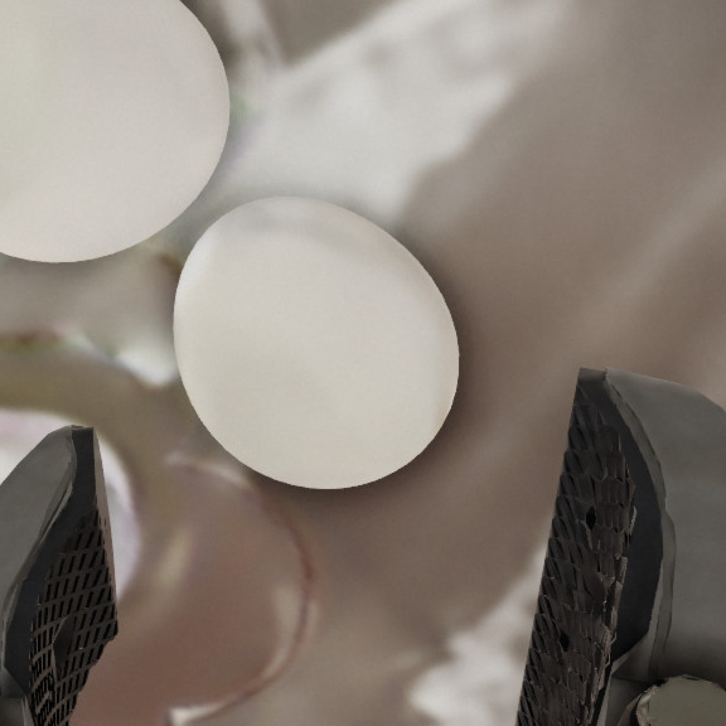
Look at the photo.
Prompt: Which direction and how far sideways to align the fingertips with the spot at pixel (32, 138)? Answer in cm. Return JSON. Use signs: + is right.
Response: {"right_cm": -4.0}

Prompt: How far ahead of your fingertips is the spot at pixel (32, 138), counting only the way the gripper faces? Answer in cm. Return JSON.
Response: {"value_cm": 2.8}

